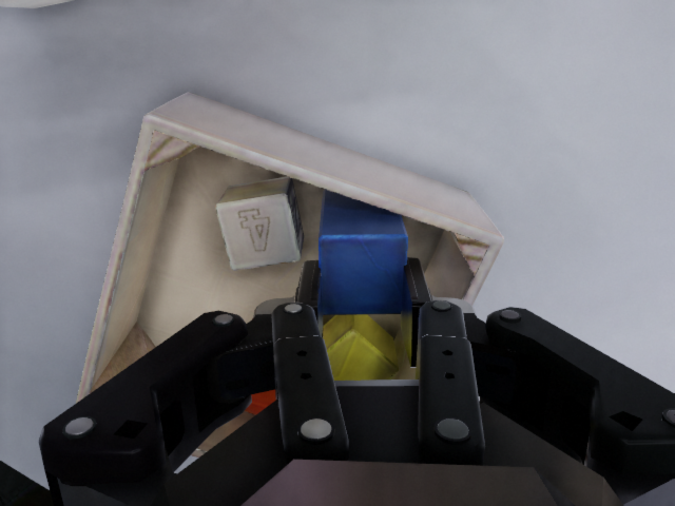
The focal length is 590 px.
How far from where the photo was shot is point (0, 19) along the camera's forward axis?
9.40 inches

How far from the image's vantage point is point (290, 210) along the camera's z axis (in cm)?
23.5

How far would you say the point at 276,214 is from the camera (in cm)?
23.5

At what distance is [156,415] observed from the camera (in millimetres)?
120

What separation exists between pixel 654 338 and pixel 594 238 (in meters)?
0.066

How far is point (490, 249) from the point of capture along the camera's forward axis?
211 millimetres

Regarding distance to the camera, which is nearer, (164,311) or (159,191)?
(159,191)

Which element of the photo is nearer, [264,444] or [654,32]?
[264,444]

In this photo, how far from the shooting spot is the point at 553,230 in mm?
273

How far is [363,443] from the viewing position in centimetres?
11.4

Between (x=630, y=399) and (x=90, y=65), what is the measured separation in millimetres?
232

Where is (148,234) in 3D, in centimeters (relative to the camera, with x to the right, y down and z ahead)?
(-7.8, -0.8, 24.3)

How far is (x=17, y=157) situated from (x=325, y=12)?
0.488 feet

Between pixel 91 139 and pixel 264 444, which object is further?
pixel 91 139

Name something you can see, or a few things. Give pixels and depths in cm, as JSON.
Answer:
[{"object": "number block", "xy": [259, 216], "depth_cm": 23.5}]

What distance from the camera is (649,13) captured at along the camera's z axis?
0.782 feet

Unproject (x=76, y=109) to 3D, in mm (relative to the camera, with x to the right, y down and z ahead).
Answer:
(-112, -62, 252)

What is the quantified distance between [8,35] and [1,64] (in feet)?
0.042
